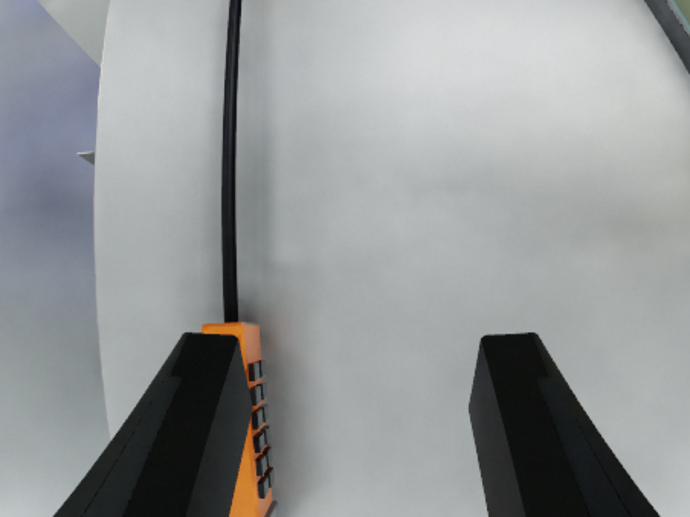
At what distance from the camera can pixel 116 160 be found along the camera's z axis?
18.7 cm

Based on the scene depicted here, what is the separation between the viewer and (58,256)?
3.305 feet

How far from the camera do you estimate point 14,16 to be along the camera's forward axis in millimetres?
1105

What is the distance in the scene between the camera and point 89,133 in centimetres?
104.3

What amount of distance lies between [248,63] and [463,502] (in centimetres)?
18.7

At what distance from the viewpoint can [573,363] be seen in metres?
0.171

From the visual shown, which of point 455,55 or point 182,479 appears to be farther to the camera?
point 455,55

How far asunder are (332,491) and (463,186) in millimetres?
121

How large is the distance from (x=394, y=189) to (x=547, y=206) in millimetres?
58

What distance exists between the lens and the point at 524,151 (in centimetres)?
18.2

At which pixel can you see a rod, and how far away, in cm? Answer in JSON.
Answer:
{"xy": [249, 497], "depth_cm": 14.4}

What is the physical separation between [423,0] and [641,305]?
6.02 inches

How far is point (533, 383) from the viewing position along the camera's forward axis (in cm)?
8.1

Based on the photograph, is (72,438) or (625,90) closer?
(625,90)

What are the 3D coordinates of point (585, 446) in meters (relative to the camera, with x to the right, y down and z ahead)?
(0.036, 0.029, 0.068)

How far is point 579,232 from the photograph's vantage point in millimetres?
177

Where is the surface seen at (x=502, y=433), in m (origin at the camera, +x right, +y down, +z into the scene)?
(0.024, 0.028, 0.073)

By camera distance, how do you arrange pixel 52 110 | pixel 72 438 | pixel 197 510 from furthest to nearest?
pixel 52 110 → pixel 72 438 → pixel 197 510
